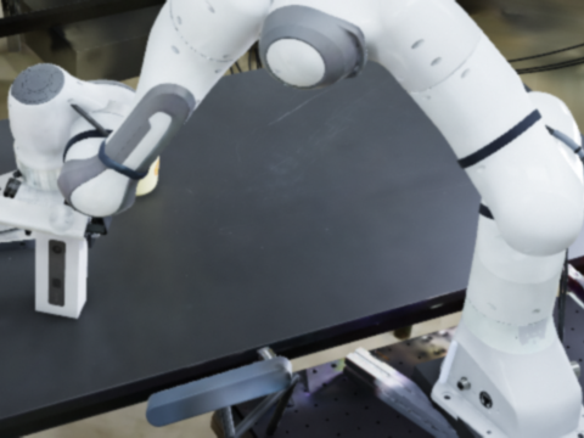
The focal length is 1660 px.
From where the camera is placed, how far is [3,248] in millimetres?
2539

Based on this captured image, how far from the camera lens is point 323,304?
2514 mm

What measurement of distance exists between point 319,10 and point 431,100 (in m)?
0.169

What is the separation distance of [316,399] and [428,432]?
15.3 centimetres

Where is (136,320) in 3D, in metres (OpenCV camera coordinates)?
(-0.229, 0.150, 2.442)

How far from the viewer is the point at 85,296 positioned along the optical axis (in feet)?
8.079

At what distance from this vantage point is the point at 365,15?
184.6 cm

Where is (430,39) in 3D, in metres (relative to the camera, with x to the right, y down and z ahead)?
(0.153, -0.198, 1.834)

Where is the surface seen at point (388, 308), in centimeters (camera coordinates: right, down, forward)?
(14.7, 13.6, 252.2)

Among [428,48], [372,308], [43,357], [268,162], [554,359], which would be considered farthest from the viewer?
[268,162]

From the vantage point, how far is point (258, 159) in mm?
2812

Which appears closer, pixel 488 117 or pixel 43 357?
pixel 488 117

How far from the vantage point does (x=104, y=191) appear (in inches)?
81.40

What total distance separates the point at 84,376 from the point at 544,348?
664 mm

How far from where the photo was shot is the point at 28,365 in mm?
2340

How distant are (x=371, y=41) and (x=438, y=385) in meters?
0.515

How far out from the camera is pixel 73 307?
2.421m

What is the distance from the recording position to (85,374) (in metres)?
2.337

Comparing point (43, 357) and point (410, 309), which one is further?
point (410, 309)

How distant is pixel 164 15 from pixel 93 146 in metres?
0.217

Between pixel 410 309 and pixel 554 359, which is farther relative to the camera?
pixel 410 309

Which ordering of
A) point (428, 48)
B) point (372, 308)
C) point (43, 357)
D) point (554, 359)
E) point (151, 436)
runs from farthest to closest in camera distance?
point (151, 436) → point (372, 308) → point (43, 357) → point (554, 359) → point (428, 48)

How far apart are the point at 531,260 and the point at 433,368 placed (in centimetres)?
24.5
